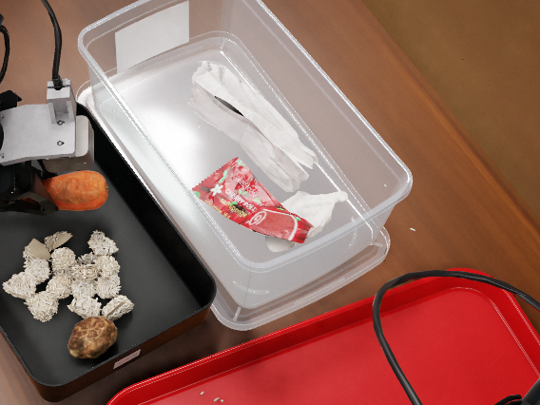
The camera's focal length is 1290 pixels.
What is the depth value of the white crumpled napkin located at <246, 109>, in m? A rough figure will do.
I'd say 1.3 metres.

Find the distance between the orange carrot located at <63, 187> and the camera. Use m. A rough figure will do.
Around 1.2 metres.

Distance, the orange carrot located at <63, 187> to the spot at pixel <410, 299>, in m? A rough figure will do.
Straight line: 0.3 metres.

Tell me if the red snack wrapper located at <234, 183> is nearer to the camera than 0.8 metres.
no

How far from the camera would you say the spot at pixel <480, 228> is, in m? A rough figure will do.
It's roughly 1.3 metres from the lens.

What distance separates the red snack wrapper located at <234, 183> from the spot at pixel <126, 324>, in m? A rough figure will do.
Approximately 0.2 metres.

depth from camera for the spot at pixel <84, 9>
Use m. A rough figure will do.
I'd estimate 1.4 metres.

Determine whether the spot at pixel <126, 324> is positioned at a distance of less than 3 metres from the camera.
yes

